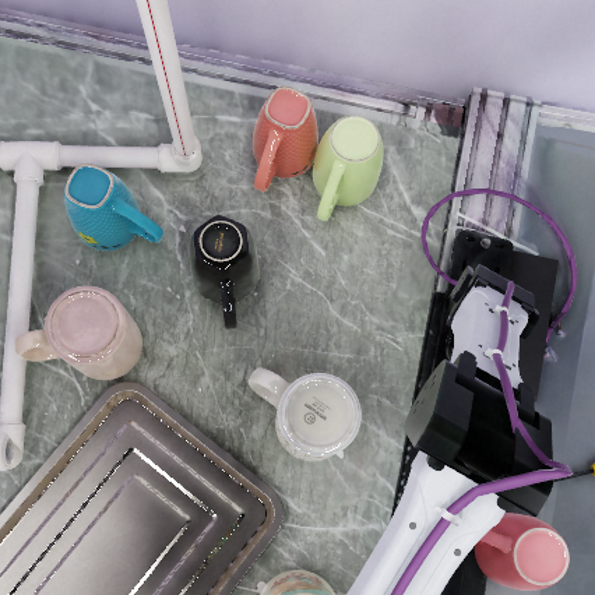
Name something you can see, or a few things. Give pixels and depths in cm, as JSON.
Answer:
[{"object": "coral red mug", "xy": [281, 148], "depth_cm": 90.7}, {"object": "grey metal baking tray", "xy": [161, 532], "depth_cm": 85.3}, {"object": "white patterned mug", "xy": [333, 416], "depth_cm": 78.5}, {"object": "blue mug", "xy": [99, 204], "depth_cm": 84.1}]

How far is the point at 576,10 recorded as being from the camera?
2.824 feet

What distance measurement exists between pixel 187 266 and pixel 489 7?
0.45m

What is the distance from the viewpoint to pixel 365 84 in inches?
40.48

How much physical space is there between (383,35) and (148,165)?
32.8 cm

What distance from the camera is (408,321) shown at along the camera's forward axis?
93.5 cm

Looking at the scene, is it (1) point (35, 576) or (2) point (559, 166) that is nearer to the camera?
(1) point (35, 576)

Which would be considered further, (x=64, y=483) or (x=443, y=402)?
(x=64, y=483)

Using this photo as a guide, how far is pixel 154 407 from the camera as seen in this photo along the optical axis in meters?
0.88

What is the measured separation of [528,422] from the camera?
55.8cm

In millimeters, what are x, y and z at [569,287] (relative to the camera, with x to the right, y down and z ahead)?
(336, -12, 955)

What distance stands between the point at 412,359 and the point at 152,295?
325 millimetres

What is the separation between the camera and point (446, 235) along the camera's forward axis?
3.168 feet

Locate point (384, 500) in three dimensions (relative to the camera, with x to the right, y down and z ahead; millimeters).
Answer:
(102, 238, 879)

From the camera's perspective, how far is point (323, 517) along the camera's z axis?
0.87 meters

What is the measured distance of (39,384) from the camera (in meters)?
0.89

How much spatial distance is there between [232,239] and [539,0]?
42.0cm

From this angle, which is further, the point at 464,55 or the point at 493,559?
the point at 464,55
